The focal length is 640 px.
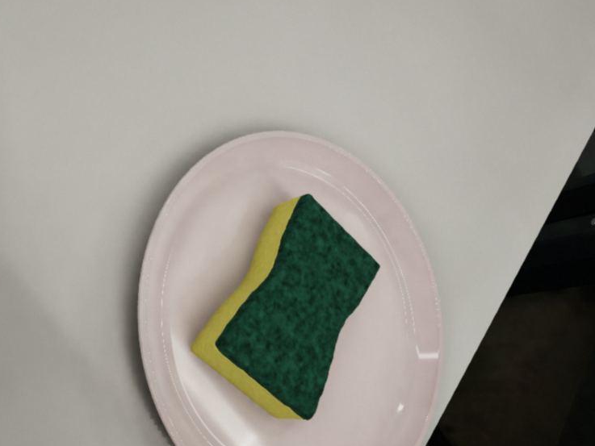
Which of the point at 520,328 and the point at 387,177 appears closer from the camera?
the point at 387,177

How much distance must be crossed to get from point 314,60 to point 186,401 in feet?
0.67

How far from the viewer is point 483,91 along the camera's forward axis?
0.48m

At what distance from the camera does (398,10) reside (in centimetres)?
43.3

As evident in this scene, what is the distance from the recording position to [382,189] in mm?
360

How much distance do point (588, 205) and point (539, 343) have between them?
21.9cm

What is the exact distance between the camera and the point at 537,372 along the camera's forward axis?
1.00m

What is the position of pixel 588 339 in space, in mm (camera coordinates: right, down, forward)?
(413, 166, 907)

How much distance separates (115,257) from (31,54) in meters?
0.09

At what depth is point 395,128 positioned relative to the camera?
1.325 ft

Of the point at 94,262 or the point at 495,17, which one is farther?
the point at 495,17

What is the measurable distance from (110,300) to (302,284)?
83mm

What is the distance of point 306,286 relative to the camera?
28.8 cm

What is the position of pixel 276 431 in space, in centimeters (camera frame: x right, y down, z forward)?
(-1.0, 9.7, 29.5)

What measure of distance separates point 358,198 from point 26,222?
18.0 centimetres

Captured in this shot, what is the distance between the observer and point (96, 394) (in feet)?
0.82

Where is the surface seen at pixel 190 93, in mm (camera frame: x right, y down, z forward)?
(-52, -63, 310)

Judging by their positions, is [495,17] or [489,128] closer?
[489,128]

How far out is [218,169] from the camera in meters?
0.30

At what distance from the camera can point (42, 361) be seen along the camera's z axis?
0.24 metres

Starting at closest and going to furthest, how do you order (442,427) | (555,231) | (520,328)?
(555,231)
(520,328)
(442,427)

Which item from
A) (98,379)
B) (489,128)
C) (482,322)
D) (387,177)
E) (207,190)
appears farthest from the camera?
(489,128)

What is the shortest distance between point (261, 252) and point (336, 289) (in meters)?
0.04
